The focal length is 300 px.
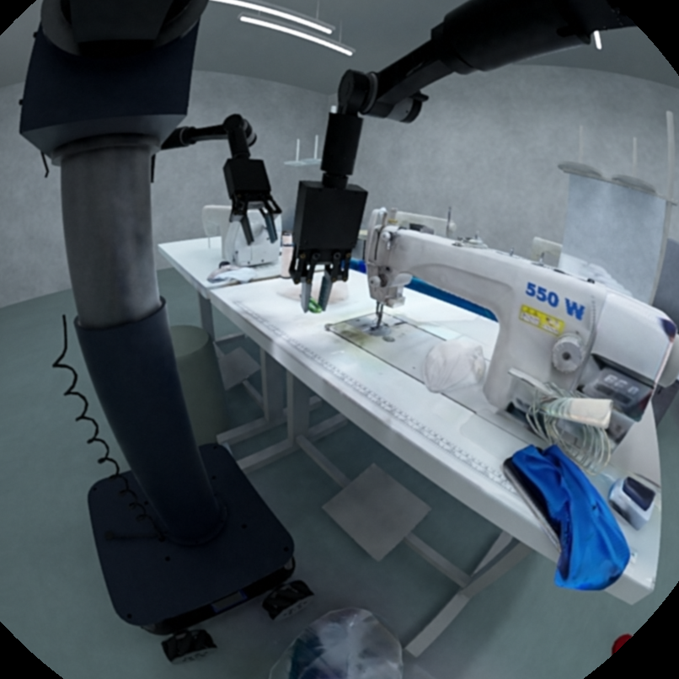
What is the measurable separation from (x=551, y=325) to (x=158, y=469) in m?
0.66

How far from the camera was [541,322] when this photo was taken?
1.122 ft

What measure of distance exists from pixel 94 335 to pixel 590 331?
64.0 cm

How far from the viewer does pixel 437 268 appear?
1.510 ft

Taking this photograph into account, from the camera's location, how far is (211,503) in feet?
1.93

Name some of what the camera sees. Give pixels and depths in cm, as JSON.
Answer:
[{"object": "sewing machine stitch dial", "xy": [568, 352], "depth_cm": 29.8}, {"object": "blue cloth", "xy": [553, 478], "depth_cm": 25.0}, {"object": "white sewing machine", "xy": [621, 369], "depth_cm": 25.9}, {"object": "smartphone", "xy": [545, 523], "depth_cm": 22.3}, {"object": "cream thread cone", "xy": [576, 412], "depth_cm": 27.8}]

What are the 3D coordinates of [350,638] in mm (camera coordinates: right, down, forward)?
(38, 709, 460)

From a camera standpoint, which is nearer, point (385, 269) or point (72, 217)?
point (72, 217)

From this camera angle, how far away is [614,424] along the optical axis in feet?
0.90

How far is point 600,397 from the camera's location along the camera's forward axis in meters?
0.28

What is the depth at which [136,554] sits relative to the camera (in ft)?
1.57

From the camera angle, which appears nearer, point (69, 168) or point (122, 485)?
point (69, 168)

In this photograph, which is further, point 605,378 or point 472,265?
point 472,265

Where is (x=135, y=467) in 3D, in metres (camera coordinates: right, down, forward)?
(-0.369, 0.241, 0.426)

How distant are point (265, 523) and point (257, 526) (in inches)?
0.90

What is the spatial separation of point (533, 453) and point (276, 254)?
3.239 feet

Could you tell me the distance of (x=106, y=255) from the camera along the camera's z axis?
28.0 cm

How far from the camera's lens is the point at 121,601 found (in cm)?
35.7
